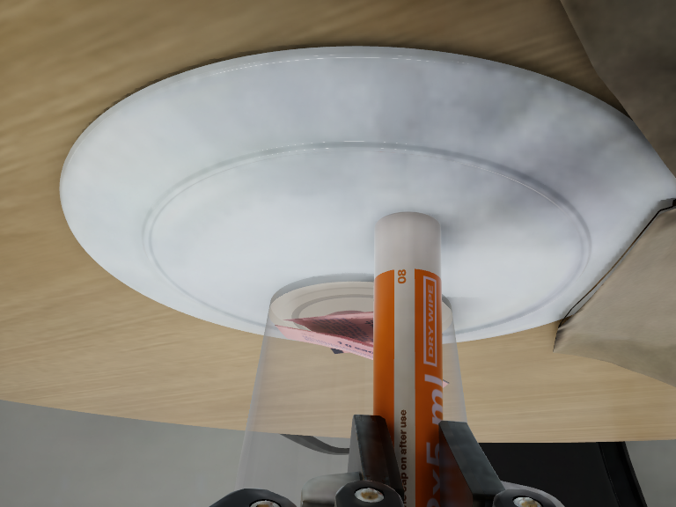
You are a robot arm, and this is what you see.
- the grey-beige napkin at pixel (624, 318) offset left or right of the fingertips (inches; use signs: + is right): 3.8
- fingertips to the grey-beige napkin at pixel (624, 318) along approach axis (inches): 3.5
- the grey-beige napkin at pixel (624, 318) vert. offset from the gripper's centerline, wrist cam (inches; positive means up): 0.4
